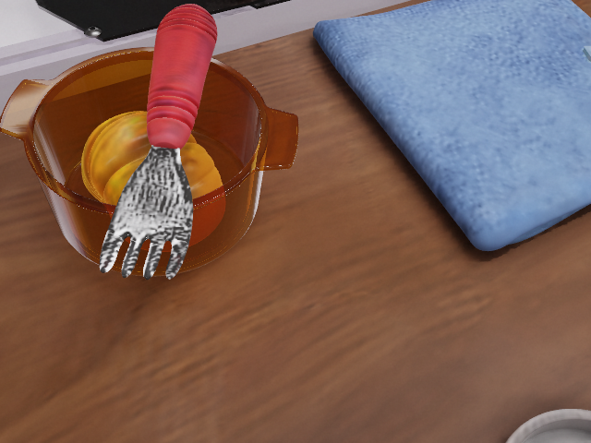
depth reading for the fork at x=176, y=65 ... 0.22 m.
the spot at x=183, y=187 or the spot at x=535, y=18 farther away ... The spot at x=535, y=18.
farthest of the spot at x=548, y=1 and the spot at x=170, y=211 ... The spot at x=548, y=1.
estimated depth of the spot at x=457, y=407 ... 0.22 m.
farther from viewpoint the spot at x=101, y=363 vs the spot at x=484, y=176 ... The spot at x=484, y=176.
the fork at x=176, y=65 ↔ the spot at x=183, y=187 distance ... 0.05 m.
